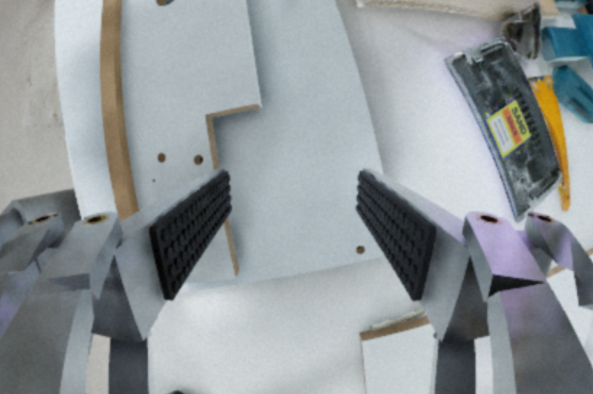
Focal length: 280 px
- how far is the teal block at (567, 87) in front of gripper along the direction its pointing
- 7.6 cm
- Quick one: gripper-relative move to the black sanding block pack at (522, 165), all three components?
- 21.6 cm to the right / 1.1 cm up / 7.7 cm forward
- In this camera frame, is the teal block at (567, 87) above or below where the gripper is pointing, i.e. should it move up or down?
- up
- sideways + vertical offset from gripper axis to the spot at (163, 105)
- 8.7 cm to the left / 4.8 cm up
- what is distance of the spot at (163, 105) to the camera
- 16.2 cm
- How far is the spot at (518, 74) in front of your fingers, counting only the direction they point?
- 8.9 cm
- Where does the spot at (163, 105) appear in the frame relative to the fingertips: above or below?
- above
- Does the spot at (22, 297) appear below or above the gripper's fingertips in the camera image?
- below
